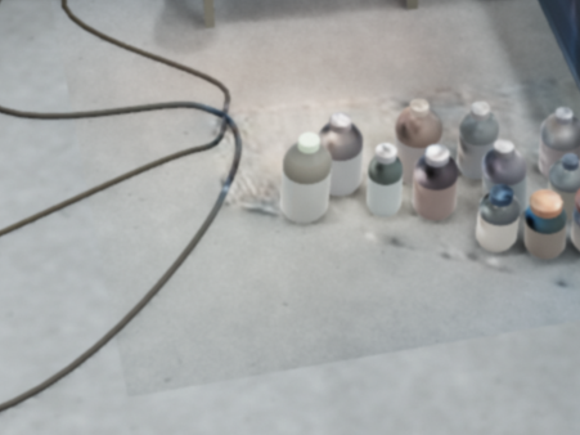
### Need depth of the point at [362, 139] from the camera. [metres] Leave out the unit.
3.72

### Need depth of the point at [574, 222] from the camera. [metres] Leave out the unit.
3.63

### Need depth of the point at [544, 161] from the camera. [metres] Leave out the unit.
3.77

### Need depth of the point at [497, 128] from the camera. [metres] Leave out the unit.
3.74

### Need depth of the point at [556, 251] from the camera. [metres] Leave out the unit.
3.65

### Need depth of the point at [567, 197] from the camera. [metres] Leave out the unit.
3.68

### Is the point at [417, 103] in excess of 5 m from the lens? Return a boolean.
False

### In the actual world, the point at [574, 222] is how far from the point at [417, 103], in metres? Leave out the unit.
0.37

